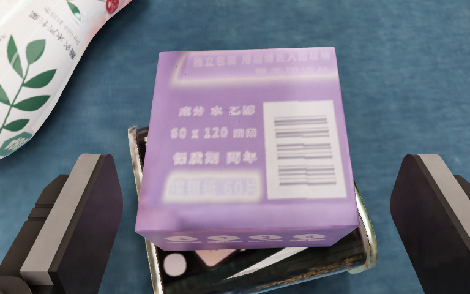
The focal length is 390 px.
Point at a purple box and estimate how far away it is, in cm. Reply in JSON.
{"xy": [253, 146], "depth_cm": 13.1}
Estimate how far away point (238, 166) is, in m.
0.13
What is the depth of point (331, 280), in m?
0.20
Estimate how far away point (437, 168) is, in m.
0.09
